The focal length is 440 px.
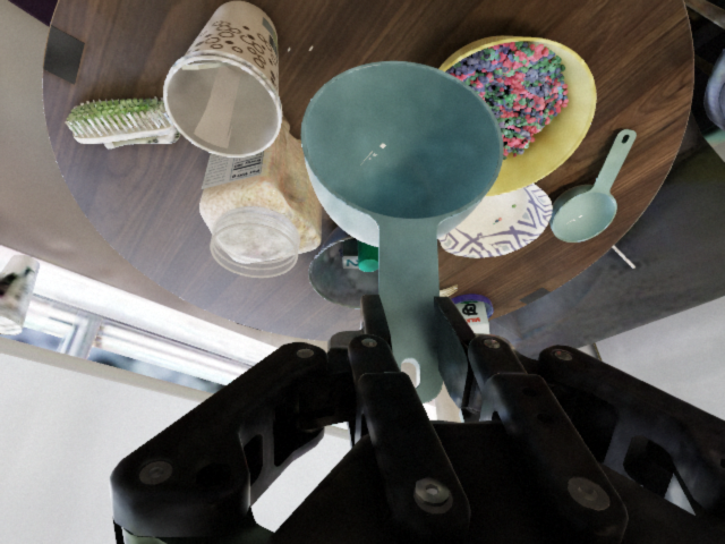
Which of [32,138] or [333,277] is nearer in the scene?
[333,277]

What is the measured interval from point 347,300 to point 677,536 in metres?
0.609

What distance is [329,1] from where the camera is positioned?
0.390 m

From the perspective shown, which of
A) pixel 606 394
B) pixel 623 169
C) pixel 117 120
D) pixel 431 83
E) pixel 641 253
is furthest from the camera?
pixel 641 253

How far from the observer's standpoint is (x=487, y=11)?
40.1cm

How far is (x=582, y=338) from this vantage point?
160.1 centimetres

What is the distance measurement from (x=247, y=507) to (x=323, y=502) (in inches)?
0.56

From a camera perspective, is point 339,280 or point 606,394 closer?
point 606,394

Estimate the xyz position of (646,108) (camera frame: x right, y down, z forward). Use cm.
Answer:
(31.4, -18.1, 48.7)

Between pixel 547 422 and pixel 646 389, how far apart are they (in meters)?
0.039

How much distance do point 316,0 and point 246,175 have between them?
16.6 centimetres

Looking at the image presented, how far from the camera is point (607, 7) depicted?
1.317 feet

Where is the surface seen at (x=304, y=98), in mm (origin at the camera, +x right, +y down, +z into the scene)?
(-61, -183, 464)

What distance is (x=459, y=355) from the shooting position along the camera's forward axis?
0.135 m

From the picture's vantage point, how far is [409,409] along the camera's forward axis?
0.089 m

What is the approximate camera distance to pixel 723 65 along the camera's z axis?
1.118m

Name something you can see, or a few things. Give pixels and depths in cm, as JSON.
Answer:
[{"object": "teal scoop", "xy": [392, 163], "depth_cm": 25.3}, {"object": "yellow bowl", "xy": [562, 136], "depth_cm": 45.3}, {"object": "white patterned cup", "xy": [233, 30], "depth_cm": 34.3}, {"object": "paper cup", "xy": [187, 84], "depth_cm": 36.5}, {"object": "small colorful lumps", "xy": [538, 99], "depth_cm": 44.0}]

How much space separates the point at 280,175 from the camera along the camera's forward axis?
425 millimetres
